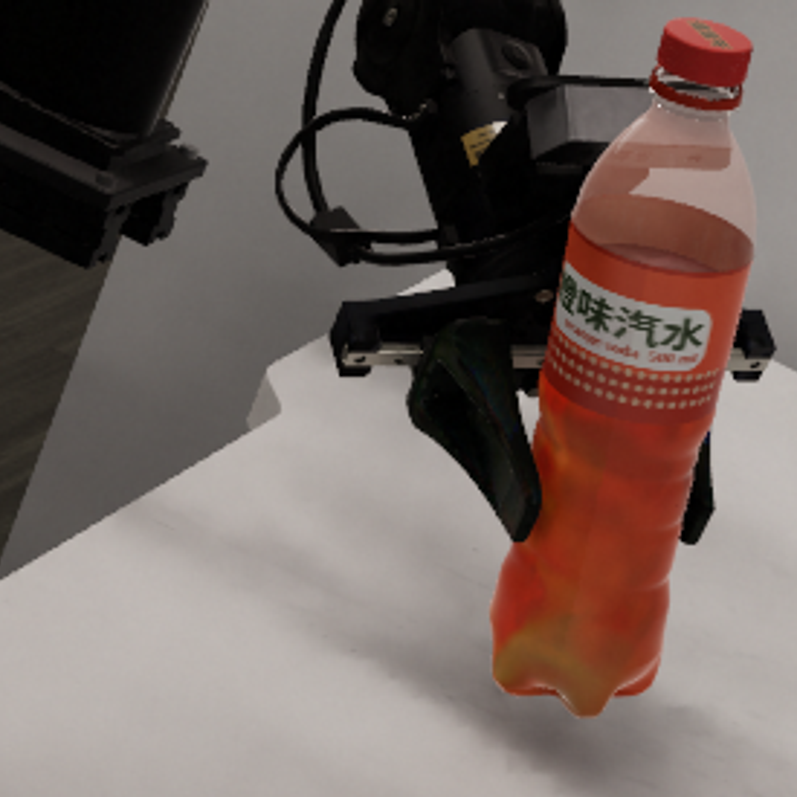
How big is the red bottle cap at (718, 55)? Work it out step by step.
Actual size ~ 3.0 cm
Edges: (660, 41), (750, 63)
Apparent size = sqrt((750 - 660)**2 + (63 - 41)**2) = 93 px
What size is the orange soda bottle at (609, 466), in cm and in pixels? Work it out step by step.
Actual size ~ 22.4 cm
Edges: (556, 698), (697, 84)
Apparent size = sqrt((697 - 556)**2 + (698 - 84)**2) = 630 px
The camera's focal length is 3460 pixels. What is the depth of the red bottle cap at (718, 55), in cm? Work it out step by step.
Distance from the camera = focal length * actual size / apparent size = 3460 * 3.0 / 93 = 111.6 cm
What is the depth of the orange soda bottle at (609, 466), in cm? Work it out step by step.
Distance from the camera = focal length * actual size / apparent size = 3460 * 22.4 / 630 = 123.0 cm
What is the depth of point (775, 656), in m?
1.412
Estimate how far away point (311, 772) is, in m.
1.121
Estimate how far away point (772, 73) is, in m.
1.865
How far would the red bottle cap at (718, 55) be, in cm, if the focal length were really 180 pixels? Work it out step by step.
Distance from the camera = focal length * actual size / apparent size = 180 * 3.0 / 93 = 5.8 cm
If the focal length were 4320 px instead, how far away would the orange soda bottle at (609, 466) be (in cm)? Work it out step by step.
Distance from the camera = focal length * actual size / apparent size = 4320 * 22.4 / 630 = 153.6 cm
